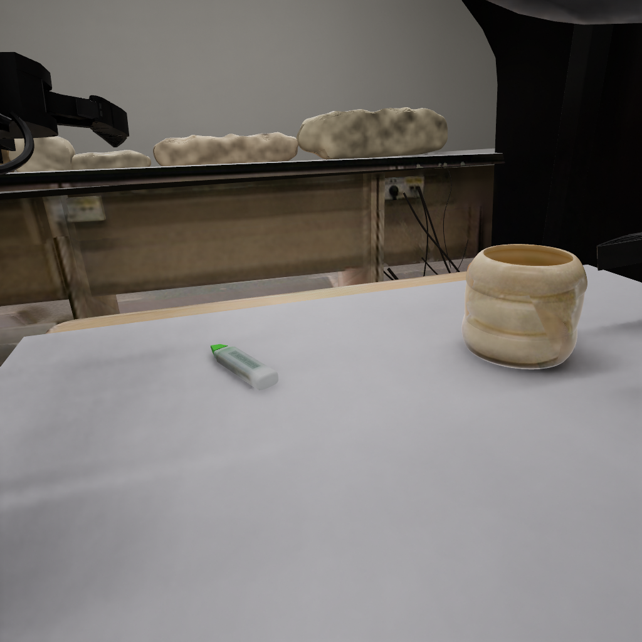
Between point (530, 57) and the beige ribbed container at pixel (530, 295), the lens is nearest to the beige ribbed container at pixel (530, 295).
Between point (149, 547) and point (64, 370), the lens is nearest to point (149, 547).
Between the highlighter pen at pixel (224, 352) and point (60, 477), the lens is nearest to point (60, 477).
Between point (208, 449) and point (385, 358), the lens is nearest to point (208, 449).
Point (291, 316) has a depth from the camera of 579 millimetres.
The estimated distance from the highlighter pen at pixel (224, 352) to the beige ribbed container at pixel (530, 295) is 287 millimetres.
Point (530, 57) lies at a distance from point (60, 477) of about 1709 millimetres.
